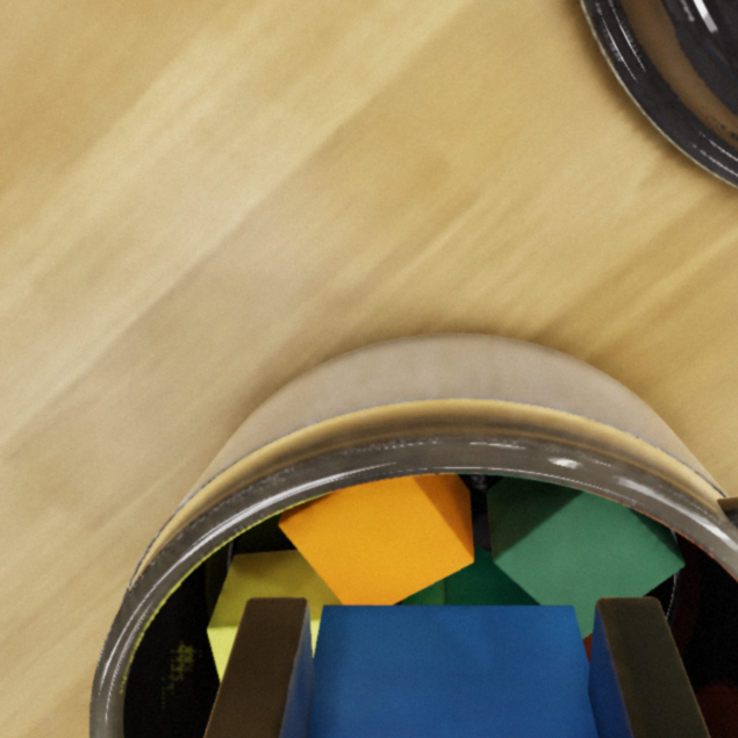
Depth of the surface at <601, 173> from the viewer?
Answer:
16.3 centimetres
distance camera the surface at <21, 398>
Answer:
18.9 centimetres
Which one is deeper in the image, the surface at <525, 134> or the surface at <95, 412>?
Answer:
the surface at <95, 412>
Camera distance of the surface at <278, 365>?
Answer:
18.2 centimetres
If I drew a straight line from the surface at <278, 365> to the surface at <525, 134>, how long would it be?
Answer:
6.7 centimetres
How far away from the viewer does the surface at <534, 114> sit?
Answer:
16.0 centimetres
does the camera sit more than 10 centimetres from the surface at <30, 407>
Answer:
yes
